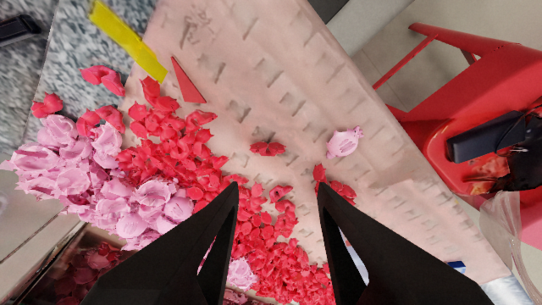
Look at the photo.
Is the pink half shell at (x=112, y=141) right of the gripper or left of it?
Left
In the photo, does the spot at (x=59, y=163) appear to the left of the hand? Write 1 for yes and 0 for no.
1
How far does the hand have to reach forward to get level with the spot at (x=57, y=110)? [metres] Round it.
Approximately 0.08m
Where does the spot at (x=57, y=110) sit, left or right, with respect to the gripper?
Left
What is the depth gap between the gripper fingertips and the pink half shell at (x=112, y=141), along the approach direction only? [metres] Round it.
Approximately 0.08m
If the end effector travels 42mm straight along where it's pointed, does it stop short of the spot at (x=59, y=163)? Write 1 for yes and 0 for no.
1
